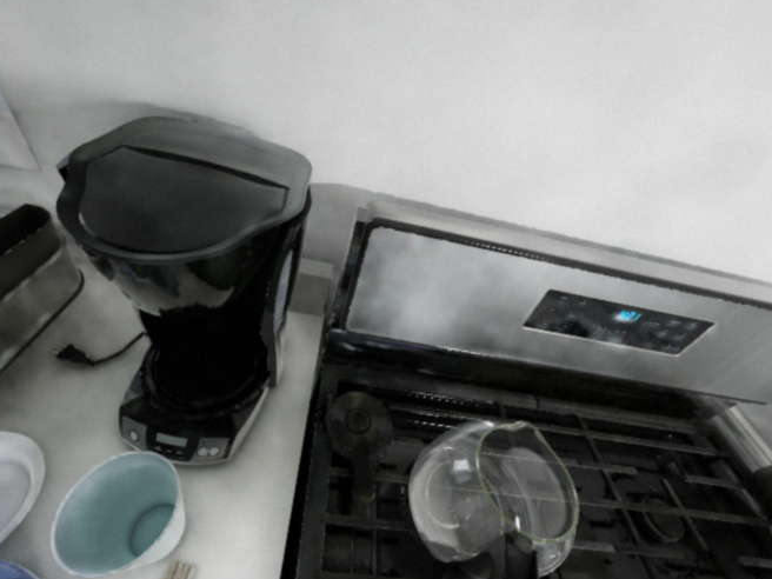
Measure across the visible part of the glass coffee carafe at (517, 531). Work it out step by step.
Actual size: about 15.0 cm
Edge pixels: (418, 531), (575, 531)
Size in the image = 575 - 418 = 157 px
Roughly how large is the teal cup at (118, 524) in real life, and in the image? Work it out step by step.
Actual size: about 8.9 cm
Edge pixels: (99, 463), (132, 568)
Size in the image = sqrt((132 - 99)^2 + (568 - 463)^2) = 110 px
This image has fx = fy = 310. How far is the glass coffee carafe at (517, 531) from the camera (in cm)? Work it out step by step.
Distance = focal length * actual size / size in the image = 310 * 15.0 / 157 = 29.6 cm
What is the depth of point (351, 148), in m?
0.416
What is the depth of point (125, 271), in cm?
21.8
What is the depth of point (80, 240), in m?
0.208
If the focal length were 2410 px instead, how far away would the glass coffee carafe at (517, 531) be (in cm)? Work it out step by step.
Distance = focal length * actual size / size in the image = 2410 * 15.0 / 157 = 230.3 cm
